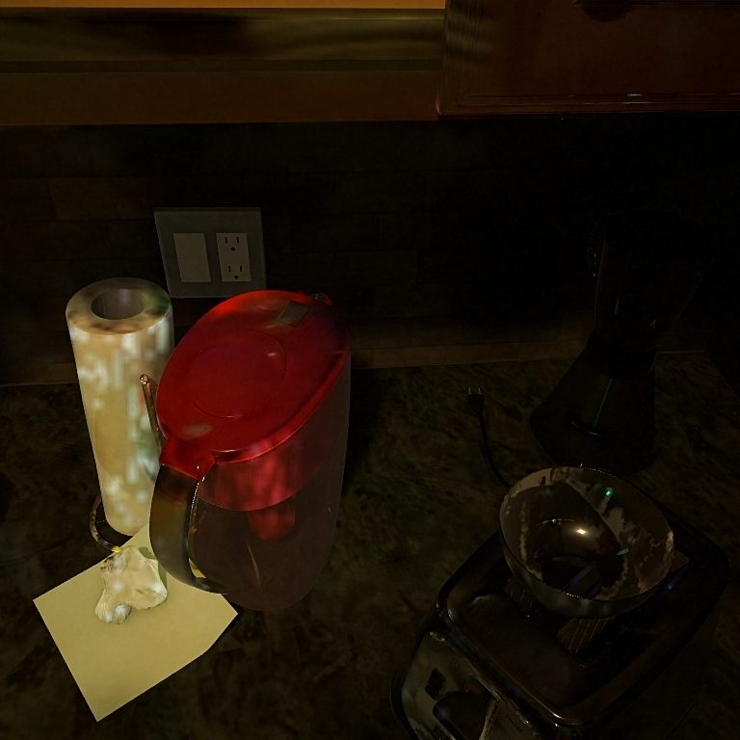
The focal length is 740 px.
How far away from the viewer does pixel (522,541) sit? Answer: Maybe 56.1 cm.
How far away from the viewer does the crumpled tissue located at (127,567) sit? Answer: Maybe 70.1 cm.
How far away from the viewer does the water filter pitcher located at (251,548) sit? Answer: Maybe 62.2 cm.
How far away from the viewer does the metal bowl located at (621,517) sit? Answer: Maybe 55.9 cm.
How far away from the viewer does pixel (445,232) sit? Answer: Maybe 87.0 cm.
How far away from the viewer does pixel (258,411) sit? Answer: Maybe 56.2 cm.
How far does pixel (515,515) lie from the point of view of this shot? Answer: Roughly 55.8 cm.
